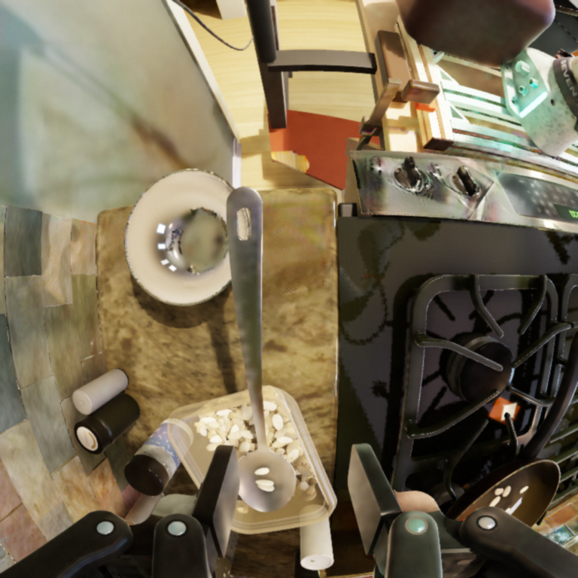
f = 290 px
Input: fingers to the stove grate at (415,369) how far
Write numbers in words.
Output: two hundred eleven millimetres
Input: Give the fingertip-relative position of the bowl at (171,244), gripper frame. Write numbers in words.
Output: one hundred thirty millimetres left, ninety-six millimetres up, two hundred eight millimetres forward
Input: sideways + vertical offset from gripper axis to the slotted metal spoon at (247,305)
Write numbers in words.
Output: twenty-nine millimetres left, forty-six millimetres up
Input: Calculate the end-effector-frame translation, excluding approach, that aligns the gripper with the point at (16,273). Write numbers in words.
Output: two hundred forty-five millimetres left, seventy-two millimetres up
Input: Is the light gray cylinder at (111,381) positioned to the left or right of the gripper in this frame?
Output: left
